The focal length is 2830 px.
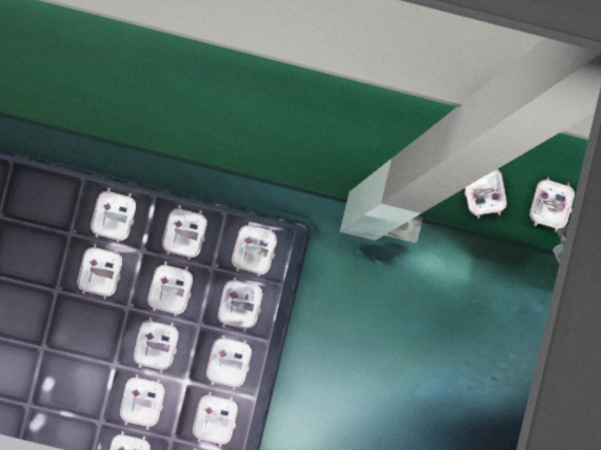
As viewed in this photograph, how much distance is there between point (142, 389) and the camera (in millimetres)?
2852

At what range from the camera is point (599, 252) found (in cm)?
149.0

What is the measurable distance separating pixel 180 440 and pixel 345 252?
0.837 feet

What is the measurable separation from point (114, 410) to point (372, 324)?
27.6 centimetres

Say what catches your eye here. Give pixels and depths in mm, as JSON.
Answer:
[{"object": "white casing", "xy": [189, 224], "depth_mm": 2869}]

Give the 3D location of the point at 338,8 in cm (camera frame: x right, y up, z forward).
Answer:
(2.9, 16.3, 213.1)

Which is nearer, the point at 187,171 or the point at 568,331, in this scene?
the point at 568,331

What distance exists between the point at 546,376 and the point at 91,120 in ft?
4.742

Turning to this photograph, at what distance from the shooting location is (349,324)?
288.3cm

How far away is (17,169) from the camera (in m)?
2.859

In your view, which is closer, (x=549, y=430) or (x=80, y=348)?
(x=549, y=430)

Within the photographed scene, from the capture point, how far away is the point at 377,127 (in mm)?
2901

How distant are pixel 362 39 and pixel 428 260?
0.790m

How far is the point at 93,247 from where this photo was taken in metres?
2.853

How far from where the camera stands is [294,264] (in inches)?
112.82

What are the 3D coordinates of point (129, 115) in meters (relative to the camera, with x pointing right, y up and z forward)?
(-0.173, 0.112, 2.878)

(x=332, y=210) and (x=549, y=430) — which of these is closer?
(x=549, y=430)

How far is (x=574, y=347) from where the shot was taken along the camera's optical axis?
1.484m
